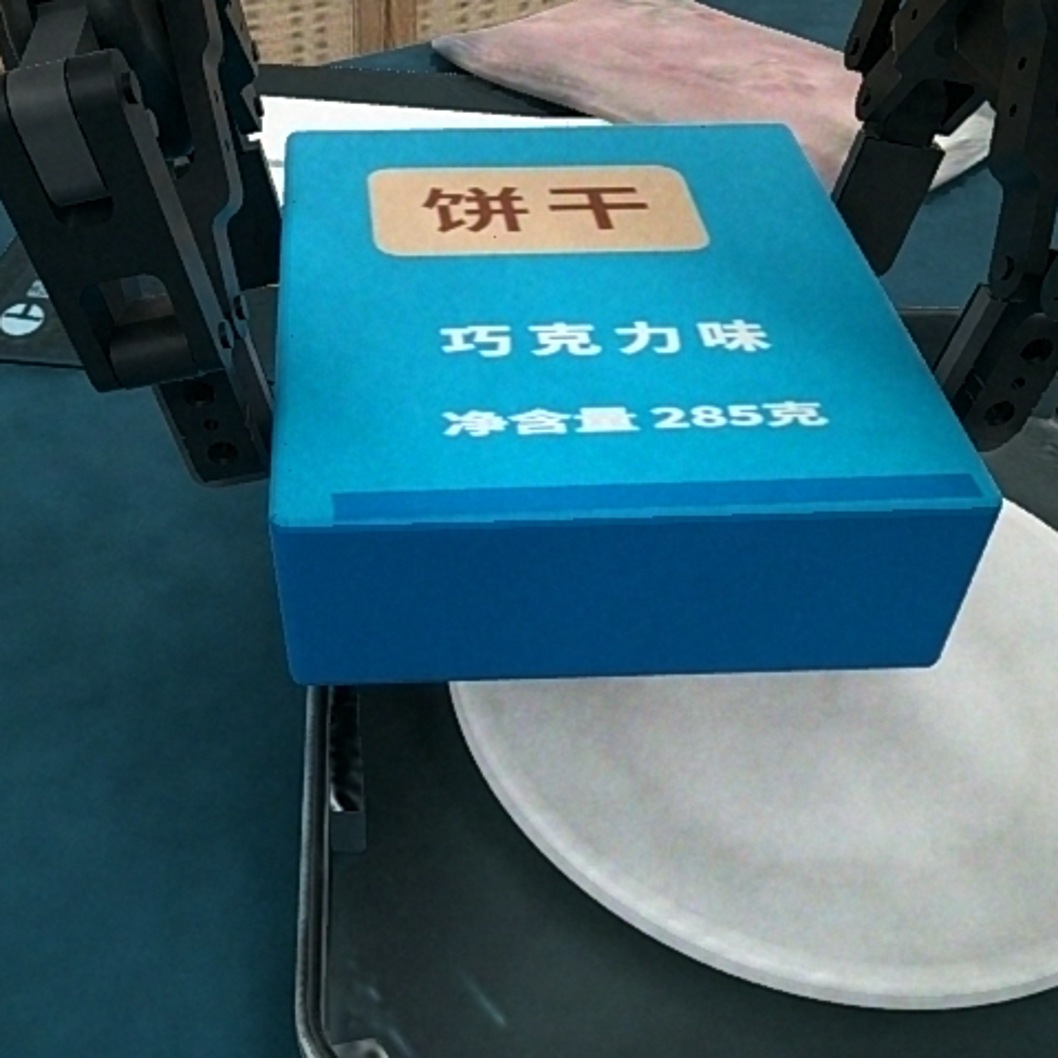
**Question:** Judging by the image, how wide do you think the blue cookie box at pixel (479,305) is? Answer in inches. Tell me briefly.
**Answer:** It's about 5.6 inches across.

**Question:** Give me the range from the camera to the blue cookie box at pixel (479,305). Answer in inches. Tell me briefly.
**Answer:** Its depth is about 11.3 inches.

